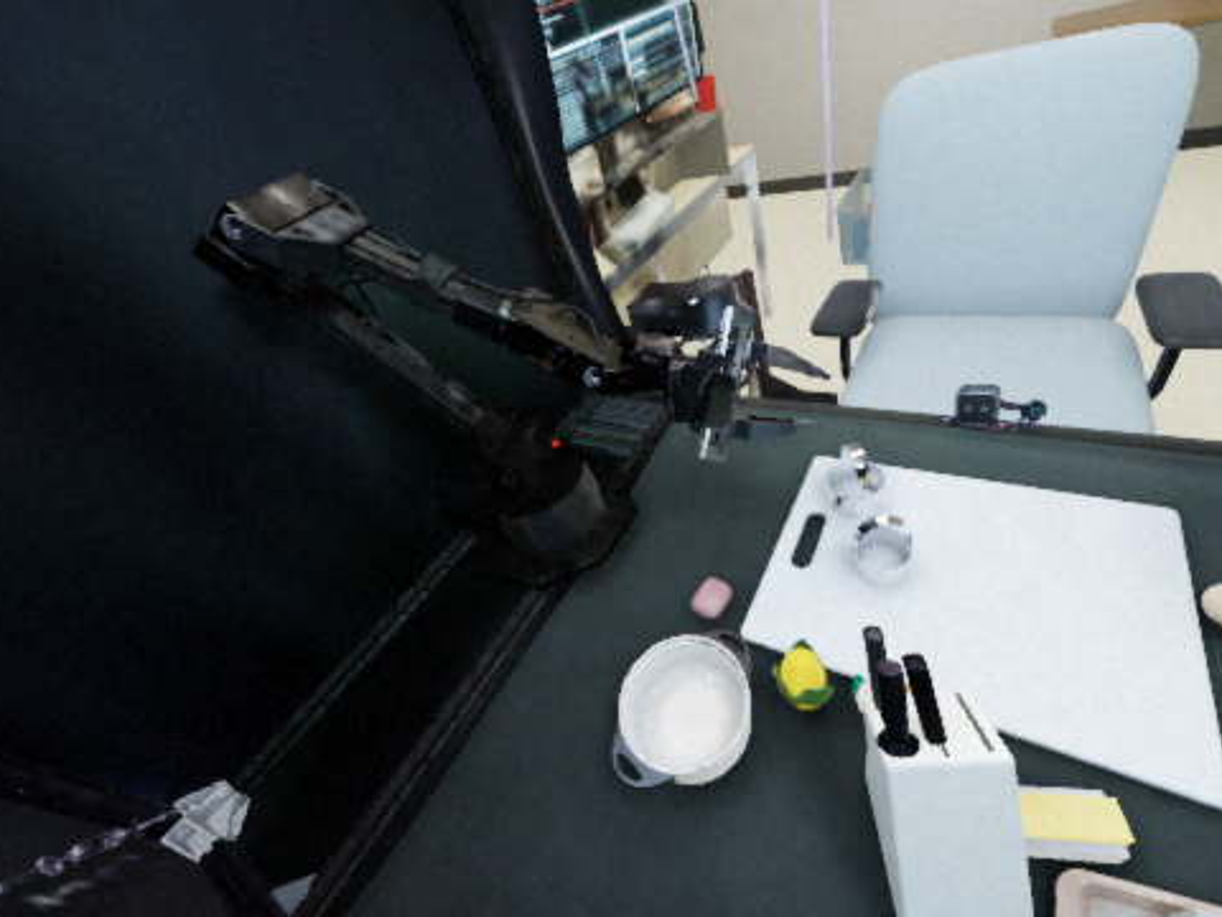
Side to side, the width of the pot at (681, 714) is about 120 millimeters.
